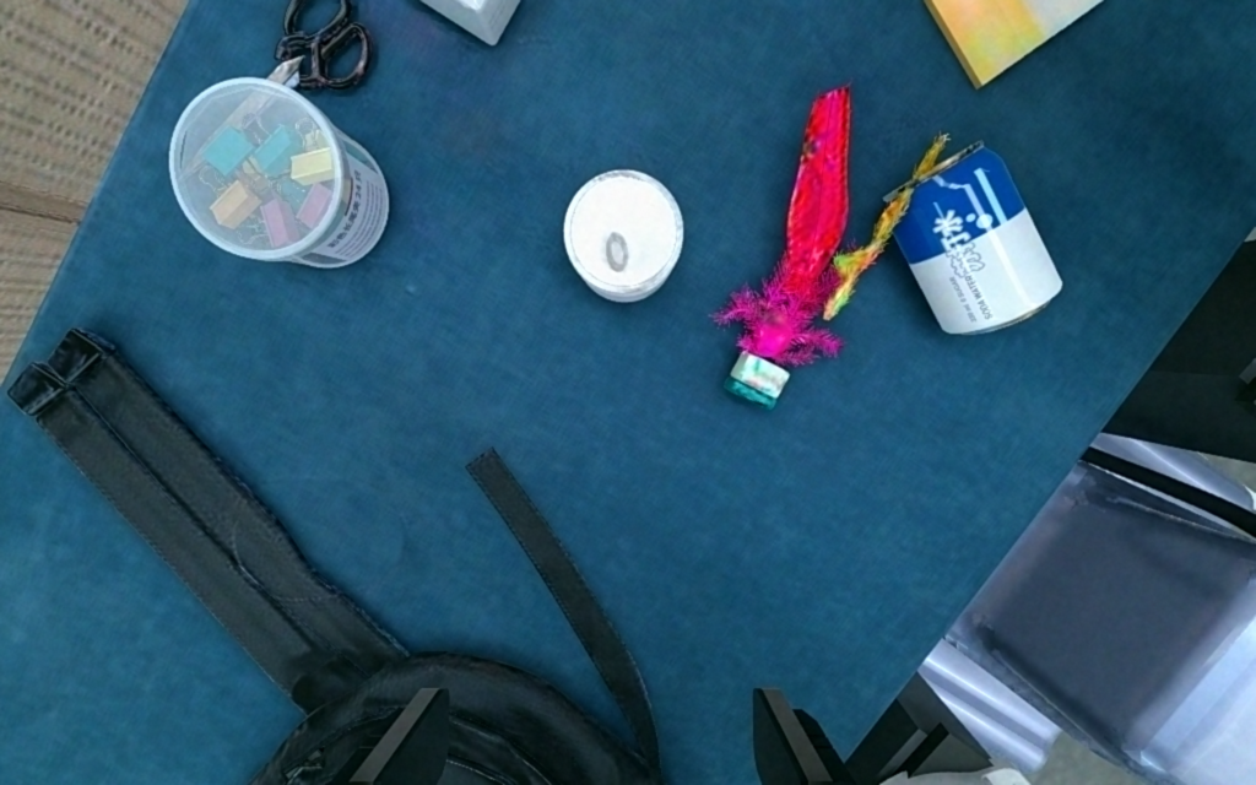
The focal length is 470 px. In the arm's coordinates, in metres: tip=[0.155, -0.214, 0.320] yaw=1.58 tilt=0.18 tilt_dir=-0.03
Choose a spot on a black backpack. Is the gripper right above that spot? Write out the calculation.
Black backpack: at (297, 637)
Going straight down, the gripper lands at: (619, 480)
Error right in the image ≈ -0.249 m
Error up in the image ≈ -0.122 m
Image right, in the arm's axes = (cos(yaw), sin(yaw)) = (cos(1.58), sin(1.58)) = (-0.009, 1.000)
Image up, in the arm's axes = (-sin(yaw), cos(yaw)) = (-1.000, -0.009)
Move = error right × image right + error up × image up = -0.249 × (-0.009, 1.000) + (-0.122) × (-1.000, -0.009) = (0.124, -0.248) m
Goal = tip + move = (0.155, -0.214) + (0.124, -0.248) = (0.279, -0.462) m
Distance to move = √(0.124² + (-0.248)²) = 0.277 m
Lined up (within 0.02 m)? 0.277 ≥ 0.02, so no
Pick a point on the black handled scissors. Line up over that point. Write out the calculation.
Black handled scissors: at (291, 80)
Going straight down, the gripper lands at: (619, 480)
Error right in the image ≈ -0.226 m
Error up in the image ≈ 0.284 m
Image right, in the arm's axes = (cos(yaw), sin(yaw)) = (cos(1.58), sin(1.58)) = (-0.009, 1.000)
Image up, in the arm's axes = (-sin(yaw), cos(yaw)) = (-1.000, -0.009)
Move = error right × image right + error up × image up = -0.226 × (-0.009, 1.000) + 0.284 × (-1.000, -0.009) = (-0.282, -0.229) m
Goal = tip + move = (0.155, -0.214) + (-0.282, -0.229) = (-0.127, -0.443) m
Distance to move = √((-0.282)² + (-0.229)²) = 0.363 m
Already lined up (within 0.02 m)? 0.363 ≥ 0.02, so no
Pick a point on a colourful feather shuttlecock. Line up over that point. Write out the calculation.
Colourful feather shuttlecock: at (828, 185)
Going straight down, the gripper lands at: (619, 480)
Error right in the image ≈ 0.132 m
Error up in the image ≈ 0.204 m
Image right, in the arm's axes = (cos(yaw), sin(yaw)) = (cos(1.58), sin(1.58)) = (-0.009, 1.000)
Image up, in the arm's axes = (-sin(yaw), cos(yaw)) = (-1.000, -0.009)
Move = error right × image right + error up × image up = 0.132 × (-0.009, 1.000) + 0.204 × (-1.000, -0.009) = (-0.205, 0.130) m
Goal = tip + move = (0.155, -0.214) + (-0.205, 0.130) = (-0.050, -0.084) m
Distance to move = √((-0.205)² + 0.130²) = 0.243 m
Already lined up (within 0.02 m)? 0.243 ≥ 0.02, so no
